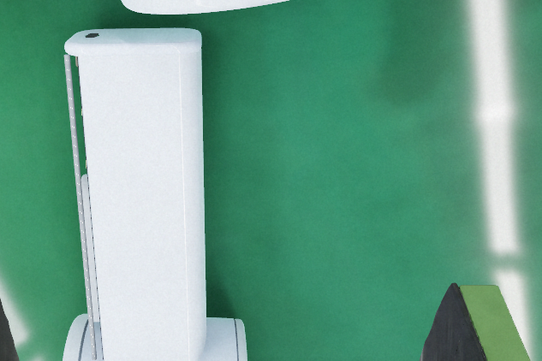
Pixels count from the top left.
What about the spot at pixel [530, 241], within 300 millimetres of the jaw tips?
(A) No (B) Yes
B
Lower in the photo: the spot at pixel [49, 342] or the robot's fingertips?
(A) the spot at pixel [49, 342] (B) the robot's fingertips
A
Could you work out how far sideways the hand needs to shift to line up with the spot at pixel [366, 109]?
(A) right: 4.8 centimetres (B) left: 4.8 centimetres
A
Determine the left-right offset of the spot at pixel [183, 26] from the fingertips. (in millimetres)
Left: 10 millimetres.
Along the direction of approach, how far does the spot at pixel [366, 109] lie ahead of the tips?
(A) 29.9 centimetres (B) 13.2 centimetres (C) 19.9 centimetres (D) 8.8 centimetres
D
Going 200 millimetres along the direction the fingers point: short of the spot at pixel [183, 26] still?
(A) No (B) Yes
A
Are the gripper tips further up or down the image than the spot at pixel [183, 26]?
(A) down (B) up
A
